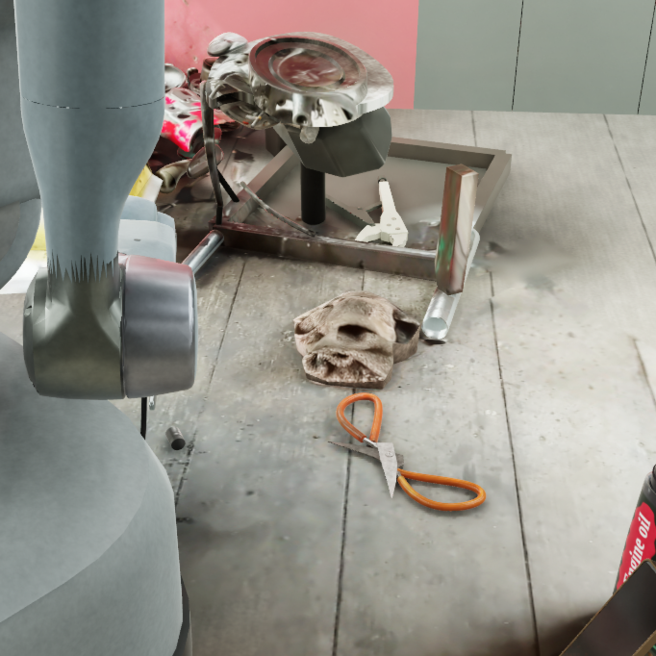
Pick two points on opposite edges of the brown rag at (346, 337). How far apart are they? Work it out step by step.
True size ≈ 16.1 cm
Edge pixels: (294, 332), (417, 344)
Size in pixels = √((417 − 294)² + (344 − 332)²) = 124 px
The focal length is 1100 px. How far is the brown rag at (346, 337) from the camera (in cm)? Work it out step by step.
Distance = focal length × true size ÷ size in pixels = 1100 × 16.1 ÷ 124 = 142.8 cm
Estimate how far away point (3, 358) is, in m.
0.934
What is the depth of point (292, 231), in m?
1.687
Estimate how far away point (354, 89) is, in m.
1.433
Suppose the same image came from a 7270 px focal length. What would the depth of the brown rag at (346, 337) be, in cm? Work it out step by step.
Distance = focal length × true size ÷ size in pixels = 7270 × 16.1 ÷ 124 = 943.9 cm
